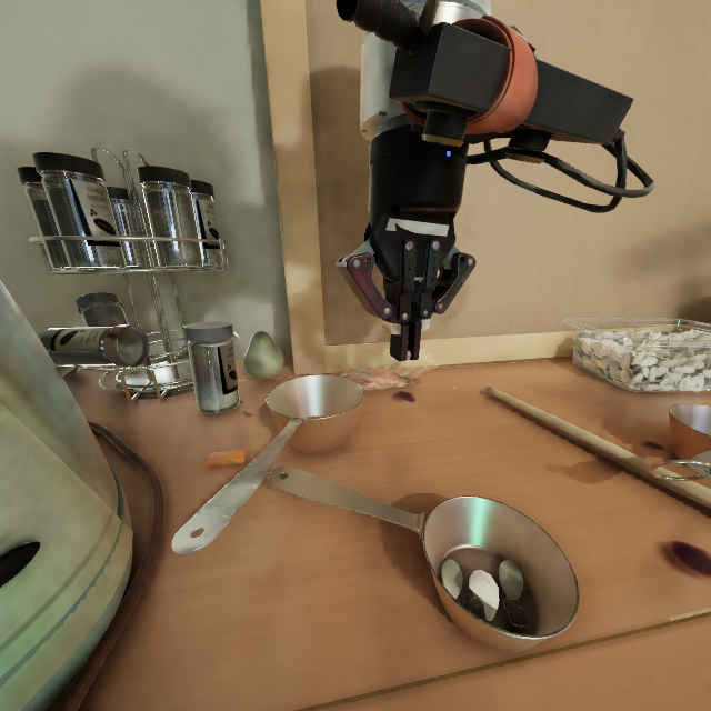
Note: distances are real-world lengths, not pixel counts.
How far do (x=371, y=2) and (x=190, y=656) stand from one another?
9.94 inches

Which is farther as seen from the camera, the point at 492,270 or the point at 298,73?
the point at 492,270

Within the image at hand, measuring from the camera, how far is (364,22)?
0.098 metres

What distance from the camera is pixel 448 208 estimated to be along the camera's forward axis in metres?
0.206

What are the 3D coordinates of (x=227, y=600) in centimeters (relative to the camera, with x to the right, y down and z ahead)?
(-6.1, 11.6, 13.1)

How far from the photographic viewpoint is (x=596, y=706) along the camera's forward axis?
0.099 meters

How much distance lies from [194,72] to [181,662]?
54.3 cm

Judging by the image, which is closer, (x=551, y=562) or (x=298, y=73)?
(x=551, y=562)

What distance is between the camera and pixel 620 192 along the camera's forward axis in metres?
0.167

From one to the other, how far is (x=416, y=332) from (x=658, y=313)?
47.2 cm

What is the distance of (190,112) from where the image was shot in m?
0.356

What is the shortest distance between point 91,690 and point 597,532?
24.8 cm

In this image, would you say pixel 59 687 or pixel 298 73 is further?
pixel 298 73

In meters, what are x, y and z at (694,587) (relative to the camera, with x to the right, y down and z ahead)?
(0.165, 0.113, 0.135)

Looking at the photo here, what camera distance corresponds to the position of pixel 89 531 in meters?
0.106

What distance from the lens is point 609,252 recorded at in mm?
406

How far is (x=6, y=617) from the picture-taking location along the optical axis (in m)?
0.081

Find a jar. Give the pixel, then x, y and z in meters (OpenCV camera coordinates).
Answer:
(222, 376), at (-0.134, 0.021, 0.281)

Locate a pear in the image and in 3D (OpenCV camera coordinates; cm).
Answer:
(259, 362), at (-12.0, 0.9, 34.6)
